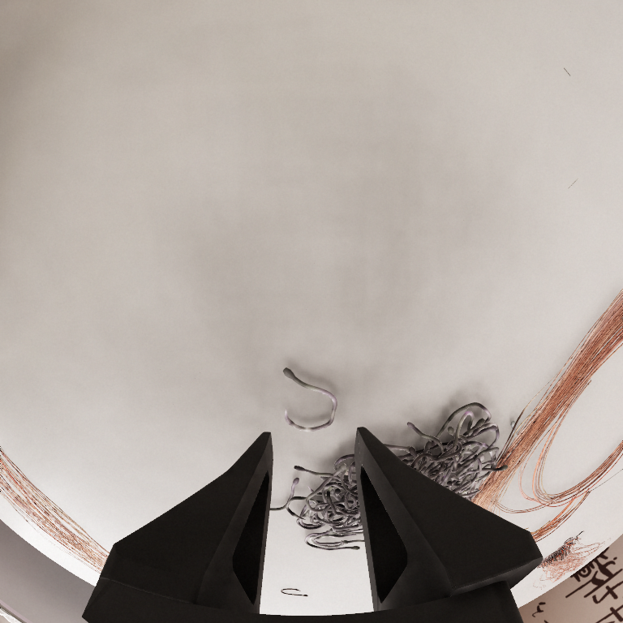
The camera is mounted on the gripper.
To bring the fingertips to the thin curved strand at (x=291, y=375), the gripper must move 0.8 centimeters to the left, 2.5 centimeters up and 0.8 centimeters forward.
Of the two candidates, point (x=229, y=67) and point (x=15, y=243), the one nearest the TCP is point (x=229, y=67).
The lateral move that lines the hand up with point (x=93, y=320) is 9.1 centimeters to the left.
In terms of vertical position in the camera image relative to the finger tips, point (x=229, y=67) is further up.
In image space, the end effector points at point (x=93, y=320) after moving up.
